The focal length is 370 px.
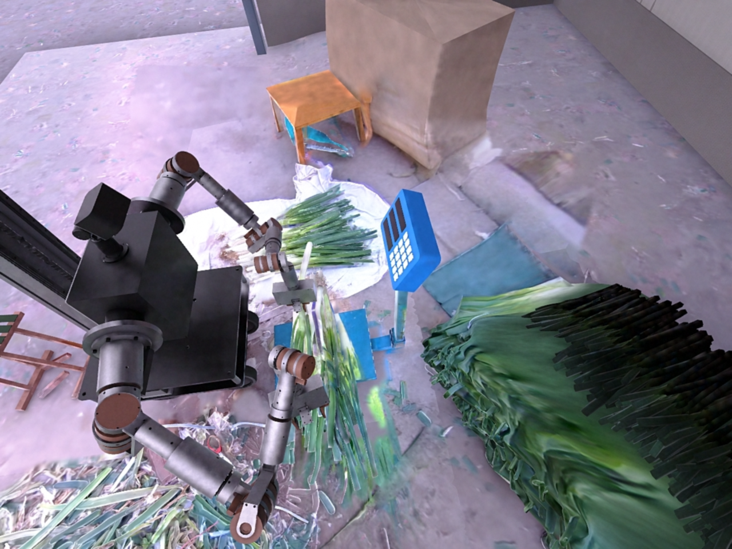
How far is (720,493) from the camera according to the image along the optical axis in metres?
1.013

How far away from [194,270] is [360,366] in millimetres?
739

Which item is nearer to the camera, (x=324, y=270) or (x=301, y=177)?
(x=324, y=270)

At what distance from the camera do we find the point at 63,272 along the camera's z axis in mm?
1033

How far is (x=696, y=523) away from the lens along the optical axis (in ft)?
3.280

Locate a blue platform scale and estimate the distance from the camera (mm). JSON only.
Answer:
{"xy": [407, 261], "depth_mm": 943}

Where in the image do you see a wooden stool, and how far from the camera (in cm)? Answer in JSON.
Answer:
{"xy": [311, 104], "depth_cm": 224.8}

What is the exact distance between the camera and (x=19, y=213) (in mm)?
918

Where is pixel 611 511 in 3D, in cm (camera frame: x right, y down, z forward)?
(66.9, 64.8, 100.7)

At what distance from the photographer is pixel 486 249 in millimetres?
1886

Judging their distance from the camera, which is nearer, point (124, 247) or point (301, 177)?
point (124, 247)

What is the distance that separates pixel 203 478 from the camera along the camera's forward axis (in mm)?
768

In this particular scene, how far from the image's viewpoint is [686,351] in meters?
1.236

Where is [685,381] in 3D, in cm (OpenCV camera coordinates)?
(102.3, 34.3, 118.1)

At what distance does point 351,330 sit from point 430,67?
130.7 centimetres

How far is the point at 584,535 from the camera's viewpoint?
101.8 cm

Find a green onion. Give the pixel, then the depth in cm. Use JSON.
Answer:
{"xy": [305, 320], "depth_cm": 139.3}

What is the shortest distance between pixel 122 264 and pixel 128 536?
3.185 feet

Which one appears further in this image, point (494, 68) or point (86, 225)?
point (494, 68)

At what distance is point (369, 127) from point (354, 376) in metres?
1.745
